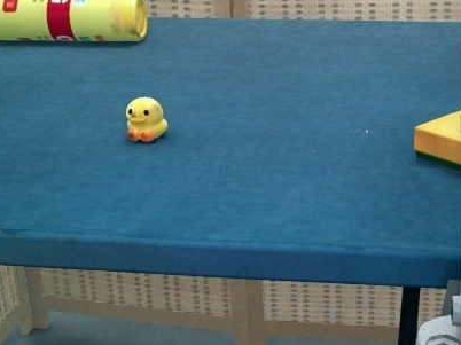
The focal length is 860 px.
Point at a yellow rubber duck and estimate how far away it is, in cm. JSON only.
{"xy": [139, 112], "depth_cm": 73.1}
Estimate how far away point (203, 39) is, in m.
1.099
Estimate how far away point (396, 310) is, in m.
1.698
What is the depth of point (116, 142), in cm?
74.1
